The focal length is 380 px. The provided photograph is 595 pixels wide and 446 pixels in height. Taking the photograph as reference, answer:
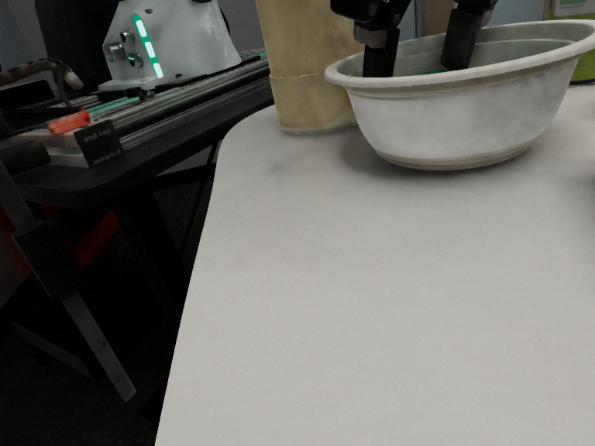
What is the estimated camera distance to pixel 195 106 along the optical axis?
0.46m

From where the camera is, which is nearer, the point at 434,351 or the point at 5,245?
the point at 434,351

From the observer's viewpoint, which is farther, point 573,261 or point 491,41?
point 491,41

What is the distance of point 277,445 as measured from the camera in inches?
4.06

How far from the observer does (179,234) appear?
194.4 centimetres

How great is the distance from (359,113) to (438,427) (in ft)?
0.59

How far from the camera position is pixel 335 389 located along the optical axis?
11.5cm

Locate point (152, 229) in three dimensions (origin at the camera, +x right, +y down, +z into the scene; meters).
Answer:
(-0.314, 0.014, 0.830)

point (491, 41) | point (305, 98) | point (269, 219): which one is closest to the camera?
point (269, 219)

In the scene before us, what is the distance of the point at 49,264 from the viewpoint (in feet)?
1.15

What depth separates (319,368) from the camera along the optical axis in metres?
0.12

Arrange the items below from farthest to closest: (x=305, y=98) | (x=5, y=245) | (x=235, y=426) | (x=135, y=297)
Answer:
(x=5, y=245)
(x=135, y=297)
(x=305, y=98)
(x=235, y=426)

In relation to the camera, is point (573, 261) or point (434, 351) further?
point (573, 261)

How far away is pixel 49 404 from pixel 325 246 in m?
1.33

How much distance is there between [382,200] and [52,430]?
1258 mm

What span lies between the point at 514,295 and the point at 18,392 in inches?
59.95

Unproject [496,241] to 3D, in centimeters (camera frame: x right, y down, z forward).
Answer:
(8.4, 0.8, 16.1)

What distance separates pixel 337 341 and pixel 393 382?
0.02 m

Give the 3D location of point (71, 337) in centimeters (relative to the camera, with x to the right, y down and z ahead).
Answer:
(-63.3, 32.0, 107.6)

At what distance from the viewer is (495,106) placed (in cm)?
18.7

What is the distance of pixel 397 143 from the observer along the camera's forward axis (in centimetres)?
22.0

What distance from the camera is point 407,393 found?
10.9cm
